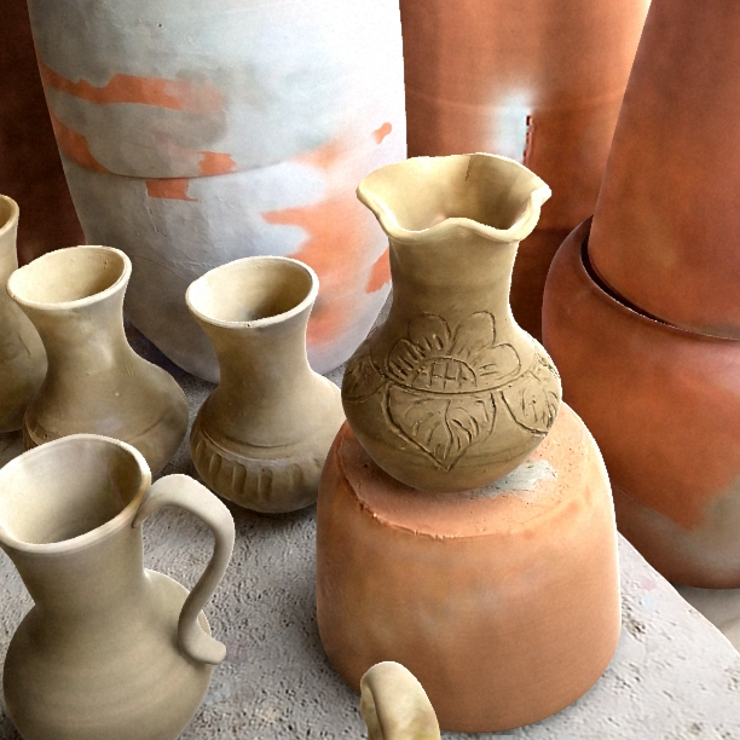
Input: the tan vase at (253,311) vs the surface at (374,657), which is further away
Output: The tan vase at (253,311)
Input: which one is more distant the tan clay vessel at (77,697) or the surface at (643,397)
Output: The surface at (643,397)
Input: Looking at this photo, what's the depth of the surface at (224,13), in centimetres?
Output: 94.1 cm
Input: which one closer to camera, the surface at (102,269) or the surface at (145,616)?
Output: The surface at (145,616)
